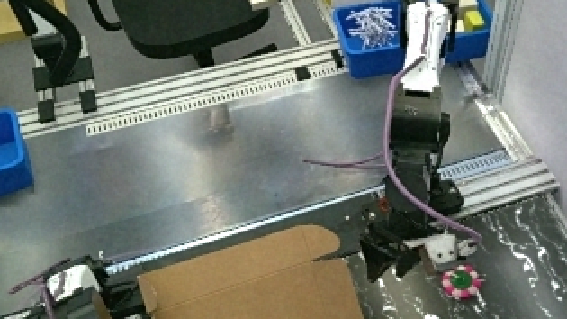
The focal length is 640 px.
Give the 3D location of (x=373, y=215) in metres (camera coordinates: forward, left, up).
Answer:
(1.234, -0.177, -0.109)

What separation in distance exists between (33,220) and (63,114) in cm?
29.7

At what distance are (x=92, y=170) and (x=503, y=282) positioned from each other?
0.874m

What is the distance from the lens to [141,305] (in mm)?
1182

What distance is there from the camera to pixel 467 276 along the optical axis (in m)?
1.142

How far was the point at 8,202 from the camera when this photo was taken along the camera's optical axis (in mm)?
1402

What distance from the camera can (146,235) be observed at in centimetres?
131.0

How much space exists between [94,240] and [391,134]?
700 mm

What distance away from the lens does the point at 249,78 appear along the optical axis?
1576mm

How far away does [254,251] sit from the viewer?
102.5cm

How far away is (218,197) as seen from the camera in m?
1.351

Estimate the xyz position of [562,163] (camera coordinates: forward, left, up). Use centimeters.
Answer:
(124.4, -56.9, -0.6)

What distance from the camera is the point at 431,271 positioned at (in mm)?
829

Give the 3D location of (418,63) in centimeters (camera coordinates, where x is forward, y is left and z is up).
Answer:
(89.8, -19.2, 13.4)

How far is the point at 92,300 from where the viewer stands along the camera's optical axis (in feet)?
2.581
